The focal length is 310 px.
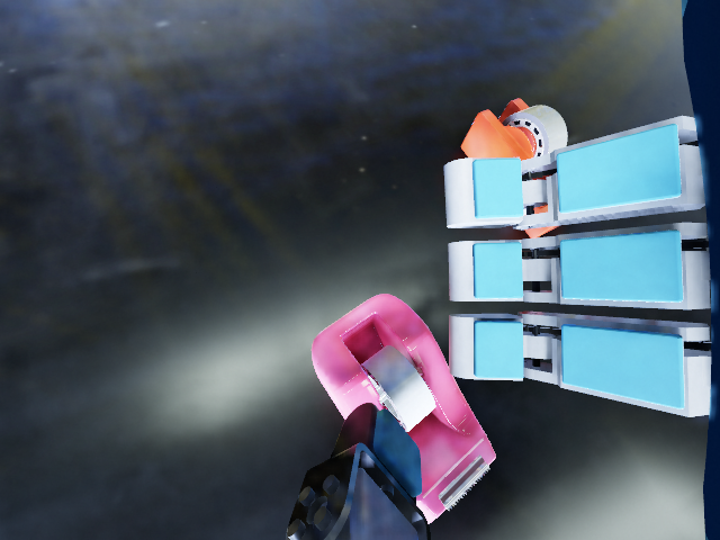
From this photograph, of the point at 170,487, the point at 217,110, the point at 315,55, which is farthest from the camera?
the point at 315,55

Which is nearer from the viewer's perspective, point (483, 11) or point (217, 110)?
point (217, 110)

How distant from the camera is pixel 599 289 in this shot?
0.10m

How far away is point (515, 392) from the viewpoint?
178 mm

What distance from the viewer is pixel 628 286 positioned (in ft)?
0.33

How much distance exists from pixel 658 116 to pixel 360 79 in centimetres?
27.4

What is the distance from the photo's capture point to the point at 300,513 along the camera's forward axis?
76mm

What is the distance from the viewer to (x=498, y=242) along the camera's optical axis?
4.78 inches

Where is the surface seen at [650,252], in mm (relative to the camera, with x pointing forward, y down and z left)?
(96, -5, -91)

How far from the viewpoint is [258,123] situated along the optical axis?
0.23 m

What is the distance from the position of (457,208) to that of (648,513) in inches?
7.79

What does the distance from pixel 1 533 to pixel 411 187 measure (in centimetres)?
27.7

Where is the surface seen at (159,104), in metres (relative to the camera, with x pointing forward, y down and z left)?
(0.227, -0.123, 0.149)

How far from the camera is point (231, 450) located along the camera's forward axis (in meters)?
0.15

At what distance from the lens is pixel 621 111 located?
276 millimetres

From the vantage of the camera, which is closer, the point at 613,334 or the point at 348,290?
the point at 613,334

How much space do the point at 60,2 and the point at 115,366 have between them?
31.2 cm
